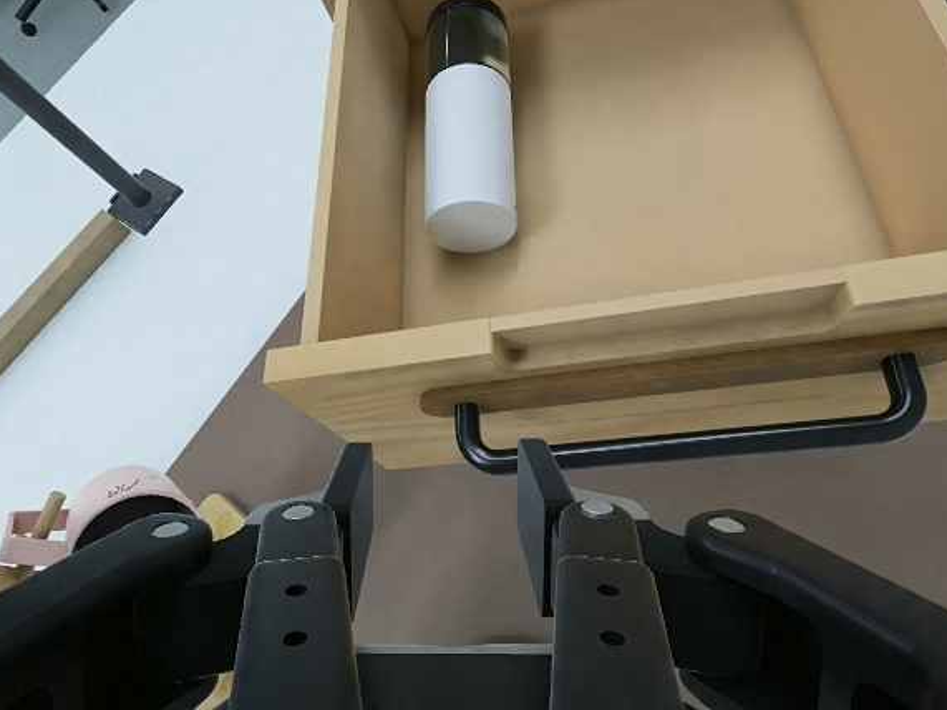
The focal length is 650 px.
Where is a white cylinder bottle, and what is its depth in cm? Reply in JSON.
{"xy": [466, 183], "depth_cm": 38.4}
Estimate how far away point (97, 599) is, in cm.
8.3
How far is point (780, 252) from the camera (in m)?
0.368
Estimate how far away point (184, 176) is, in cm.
84.1
